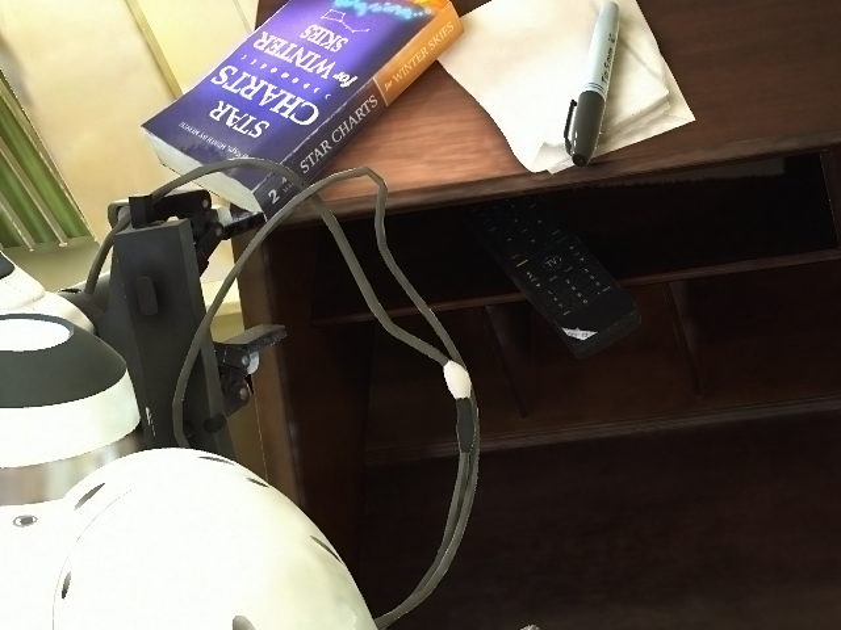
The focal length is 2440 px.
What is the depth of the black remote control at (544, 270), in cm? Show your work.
True size ≈ 5.1 cm
Edge pixels: (520, 291), (580, 241)
Size in pixels = √((580 − 520)² + (291 − 241)²) = 78 px
Distance from the camera = focal length × true size ÷ size in pixels = 2440 × 5.1 ÷ 78 = 159.5 cm
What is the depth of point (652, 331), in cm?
173.1
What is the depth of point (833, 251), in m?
1.562
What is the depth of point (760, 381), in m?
1.676
